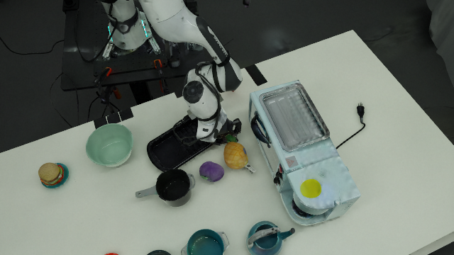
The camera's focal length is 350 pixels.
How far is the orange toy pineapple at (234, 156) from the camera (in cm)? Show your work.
Physical size ≈ 8.4 cm
Edges: (224, 162), (246, 151)
Apparent size = √((246 − 224)² + (162 − 151)²) = 25 px
Distance = focal length × physical size ÷ apparent size = 350 × 8.4 ÷ 25 = 117.6 cm
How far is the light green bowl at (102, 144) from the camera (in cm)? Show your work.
Physical size ≈ 16.1 cm
Edges: (86, 144), (133, 144)
Apparent size = 133 − 86 = 47 px
Distance = focal length × physical size ÷ apparent size = 350 × 16.1 ÷ 47 = 119.9 cm
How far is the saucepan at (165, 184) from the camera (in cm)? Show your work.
Physical size ≈ 11.2 cm
Edges: (162, 199), (170, 169)
Apparent size = √((170 − 162)² + (199 − 169)²) = 31 px
Distance = focal length × physical size ÷ apparent size = 350 × 11.2 ÷ 31 = 126.5 cm
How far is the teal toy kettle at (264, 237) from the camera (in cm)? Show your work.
Physical size ≈ 12.9 cm
Edges: (246, 237), (287, 237)
Apparent size = 287 − 246 = 41 px
Distance = focal length × physical size ÷ apparent size = 350 × 12.9 ÷ 41 = 110.1 cm
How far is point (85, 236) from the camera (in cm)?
116.1
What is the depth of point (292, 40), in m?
2.655
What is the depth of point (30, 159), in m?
1.306
